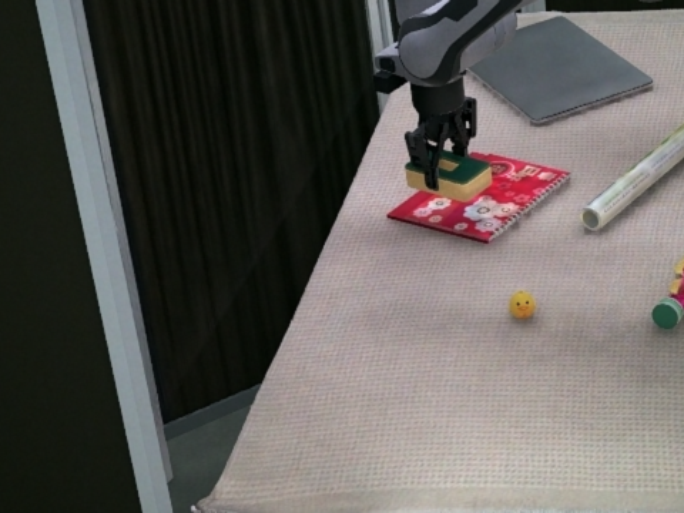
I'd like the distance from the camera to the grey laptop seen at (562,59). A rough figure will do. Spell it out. Four hundred one centimetres.
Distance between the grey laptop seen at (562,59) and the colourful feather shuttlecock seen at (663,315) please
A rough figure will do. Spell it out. Eighty-one centimetres.
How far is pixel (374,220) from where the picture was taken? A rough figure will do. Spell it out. Three hundred sixty-seven centimetres.
